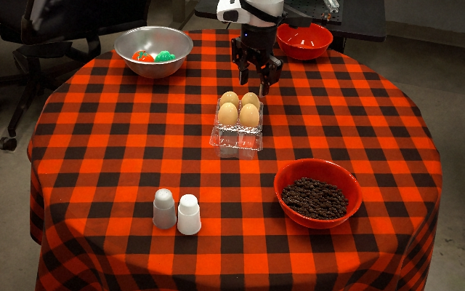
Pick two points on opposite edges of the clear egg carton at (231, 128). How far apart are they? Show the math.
True size ≈ 10.5 cm
Edge pixels: (213, 127), (260, 131)
Apparent size = sqrt((260 - 213)^2 + (131 - 127)^2) = 47 px
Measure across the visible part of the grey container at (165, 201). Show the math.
True size ≈ 3.8 cm
Edge pixels: (153, 208), (175, 208)
Apparent size = 175 - 153 = 22 px
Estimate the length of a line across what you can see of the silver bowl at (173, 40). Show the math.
True size ≈ 18.0 cm
Edge pixels: (116, 52), (189, 52)
Apparent size = 189 - 116 = 73 px
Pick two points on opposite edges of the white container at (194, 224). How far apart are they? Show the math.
True size ≈ 3.8 cm
Edge pixels: (178, 214), (199, 214)
Apparent size = 199 - 178 = 21 px
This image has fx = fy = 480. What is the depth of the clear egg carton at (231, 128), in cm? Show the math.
Depth = focal length * true size / apparent size = 480 * 10.5 / 47 = 107.2 cm
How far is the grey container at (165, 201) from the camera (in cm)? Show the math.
Depth = focal length * true size / apparent size = 480 * 3.8 / 22 = 82.9 cm
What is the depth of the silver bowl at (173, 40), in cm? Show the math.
Depth = focal length * true size / apparent size = 480 * 18.0 / 73 = 118.4 cm
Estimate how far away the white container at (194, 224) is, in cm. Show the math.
Depth = focal length * true size / apparent size = 480 * 3.8 / 21 = 86.9 cm
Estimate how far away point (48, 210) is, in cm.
90.4
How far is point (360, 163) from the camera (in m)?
1.030
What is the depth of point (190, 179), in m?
0.963
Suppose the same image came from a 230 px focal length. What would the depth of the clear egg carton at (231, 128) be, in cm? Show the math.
Depth = focal length * true size / apparent size = 230 * 10.5 / 47 = 51.4 cm
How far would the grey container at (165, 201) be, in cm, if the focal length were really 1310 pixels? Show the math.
Depth = focal length * true size / apparent size = 1310 * 3.8 / 22 = 226.3 cm
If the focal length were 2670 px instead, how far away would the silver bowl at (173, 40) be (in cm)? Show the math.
Depth = focal length * true size / apparent size = 2670 * 18.0 / 73 = 658.4 cm
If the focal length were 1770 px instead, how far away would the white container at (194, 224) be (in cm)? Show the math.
Depth = focal length * true size / apparent size = 1770 * 3.8 / 21 = 320.3 cm
